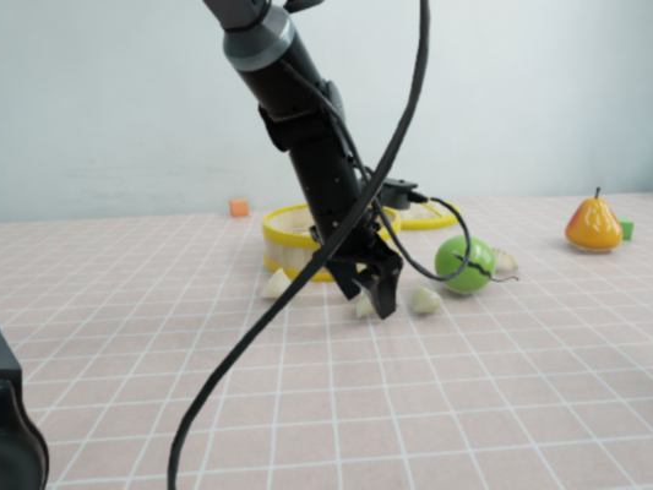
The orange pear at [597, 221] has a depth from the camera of 25.3 inches.
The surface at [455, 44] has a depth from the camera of 36.2 inches.
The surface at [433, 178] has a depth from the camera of 39.9 inches.
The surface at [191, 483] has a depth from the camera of 11.3 inches.
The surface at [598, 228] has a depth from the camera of 25.2 inches.
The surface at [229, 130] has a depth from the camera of 37.3 inches.
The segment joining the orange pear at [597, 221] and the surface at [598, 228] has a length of 0.5 inches.
